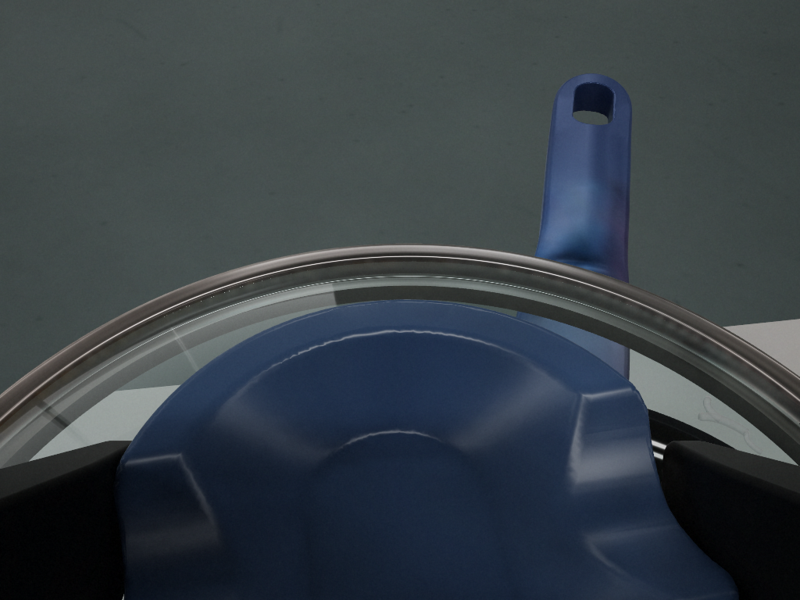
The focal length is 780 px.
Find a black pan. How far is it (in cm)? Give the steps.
Pixel: (578, 217)
Edge pixels: (544, 177), (630, 178)
Apparent span = √((630 - 544)² + (178 - 177)²) = 86 px
Actual span ≈ 3.0 cm
Depth = focal length · actual span / apparent span = 780 · 3.0 / 86 = 27.2 cm
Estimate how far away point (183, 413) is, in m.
0.083
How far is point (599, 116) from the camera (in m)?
1.859
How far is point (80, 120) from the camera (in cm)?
184.2
